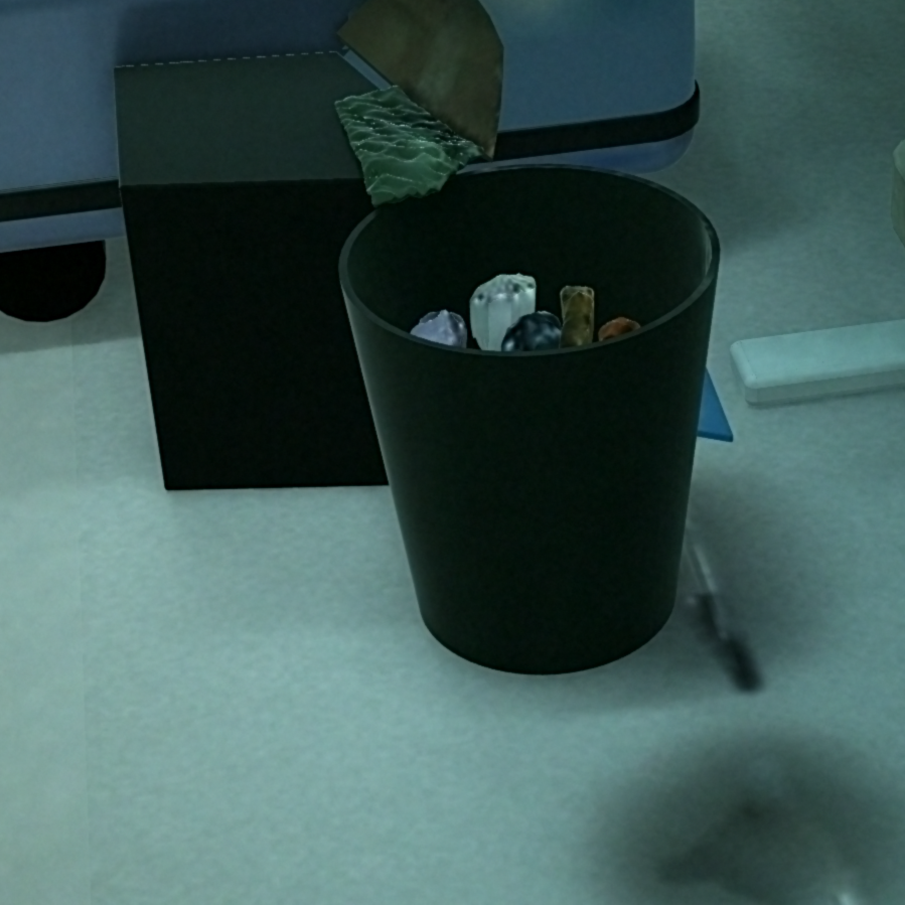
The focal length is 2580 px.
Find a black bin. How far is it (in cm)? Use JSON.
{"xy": [576, 389], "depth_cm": 172.4}
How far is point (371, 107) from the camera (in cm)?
202.4
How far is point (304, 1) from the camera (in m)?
2.157
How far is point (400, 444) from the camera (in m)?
1.813
